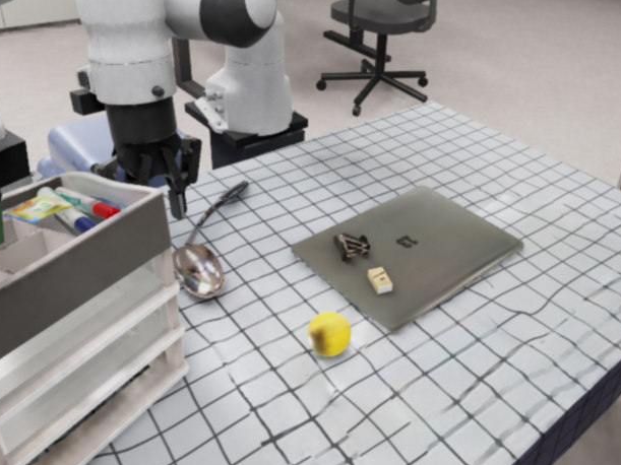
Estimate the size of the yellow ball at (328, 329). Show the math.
Actual span ≈ 5.3 cm
Edge pixels: (328, 310), (328, 356)
Span in pixels = 356 - 310 = 46 px
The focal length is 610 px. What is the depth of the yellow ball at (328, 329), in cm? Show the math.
Depth = focal length × actual span / span in pixels = 610 × 5.3 / 46 = 70.3 cm
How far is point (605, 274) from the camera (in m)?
0.926
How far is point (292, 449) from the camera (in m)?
0.628
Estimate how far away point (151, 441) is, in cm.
62.2
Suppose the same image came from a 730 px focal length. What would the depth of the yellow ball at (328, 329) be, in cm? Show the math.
Depth = focal length × actual span / span in pixels = 730 × 5.3 / 46 = 84.1 cm
